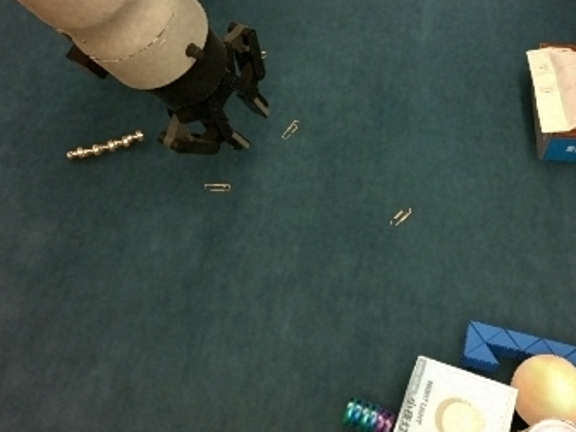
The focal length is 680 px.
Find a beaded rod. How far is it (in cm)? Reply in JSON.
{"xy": [79, 152], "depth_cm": 72.8}
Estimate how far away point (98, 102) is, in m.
0.779
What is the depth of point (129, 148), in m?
0.746
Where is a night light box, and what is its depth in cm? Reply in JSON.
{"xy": [459, 422], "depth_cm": 53.7}
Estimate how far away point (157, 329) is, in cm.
63.7
